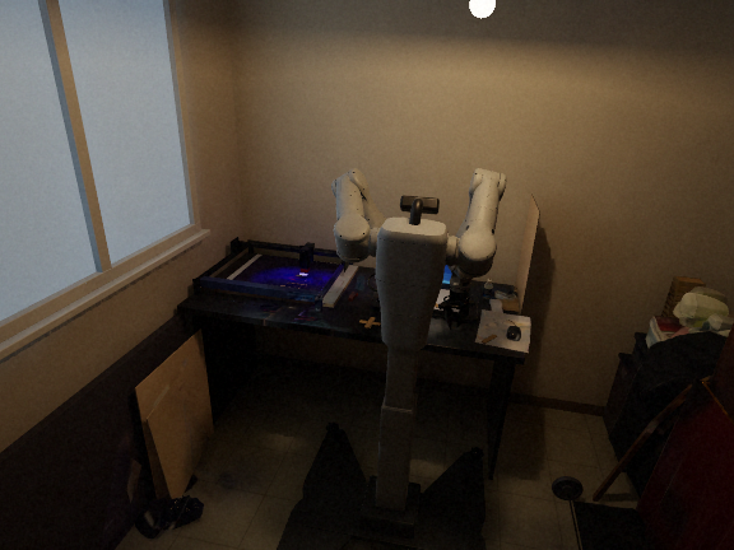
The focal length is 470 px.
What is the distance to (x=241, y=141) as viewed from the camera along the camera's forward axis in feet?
7.910

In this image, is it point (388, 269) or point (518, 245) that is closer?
point (388, 269)

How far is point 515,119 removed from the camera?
2.075 m

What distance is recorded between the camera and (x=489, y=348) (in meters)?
1.795

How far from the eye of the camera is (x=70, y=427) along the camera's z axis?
1.531 m

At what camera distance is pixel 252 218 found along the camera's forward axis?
2.568 m

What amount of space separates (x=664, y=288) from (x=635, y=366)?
41.4cm

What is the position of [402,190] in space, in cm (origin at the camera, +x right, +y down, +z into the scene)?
(17.9, -42.4, 232.1)

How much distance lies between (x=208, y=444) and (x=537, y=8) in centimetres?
247.2

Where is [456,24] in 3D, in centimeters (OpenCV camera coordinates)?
(39.0, -107.7, 198.4)

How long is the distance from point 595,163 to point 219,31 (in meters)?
1.807

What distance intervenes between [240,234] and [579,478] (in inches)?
83.26

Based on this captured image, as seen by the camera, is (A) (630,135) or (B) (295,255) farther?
(B) (295,255)

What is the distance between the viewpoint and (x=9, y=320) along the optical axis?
50.98 inches

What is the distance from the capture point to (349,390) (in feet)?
8.950

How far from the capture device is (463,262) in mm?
1408

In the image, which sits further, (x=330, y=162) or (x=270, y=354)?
(x=270, y=354)
